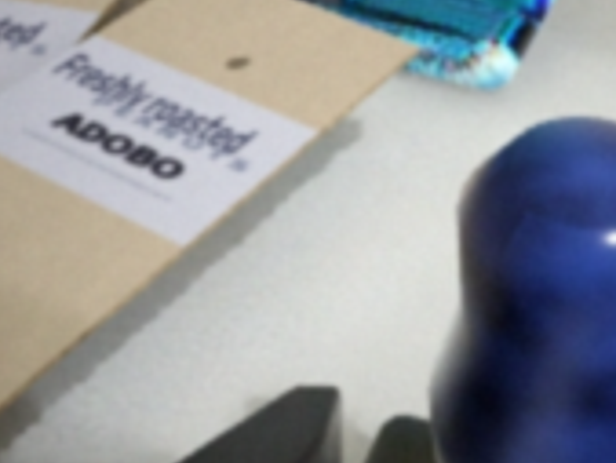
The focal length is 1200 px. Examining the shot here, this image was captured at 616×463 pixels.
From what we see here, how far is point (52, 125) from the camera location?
0.186 metres

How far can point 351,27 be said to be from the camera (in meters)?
0.201

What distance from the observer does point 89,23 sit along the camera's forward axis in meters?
0.210

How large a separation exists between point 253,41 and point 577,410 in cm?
12.6

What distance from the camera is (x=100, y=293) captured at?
0.524 feet

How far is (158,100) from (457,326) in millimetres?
107

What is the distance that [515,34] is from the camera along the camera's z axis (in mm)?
232

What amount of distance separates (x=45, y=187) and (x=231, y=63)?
3.7cm

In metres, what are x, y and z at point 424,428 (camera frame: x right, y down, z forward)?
(0.012, 0.020, 0.123)

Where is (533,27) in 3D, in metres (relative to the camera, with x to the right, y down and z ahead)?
(0.045, -0.041, 0.238)

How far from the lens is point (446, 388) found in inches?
3.66

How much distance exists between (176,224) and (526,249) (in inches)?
3.77

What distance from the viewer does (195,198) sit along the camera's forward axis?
0.172m

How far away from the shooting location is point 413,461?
0.120 meters

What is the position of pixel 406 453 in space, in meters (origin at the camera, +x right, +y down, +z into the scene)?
(0.010, 0.022, 0.121)

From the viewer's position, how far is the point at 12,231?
0.556 feet

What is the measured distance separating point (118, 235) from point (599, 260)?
3.98 inches
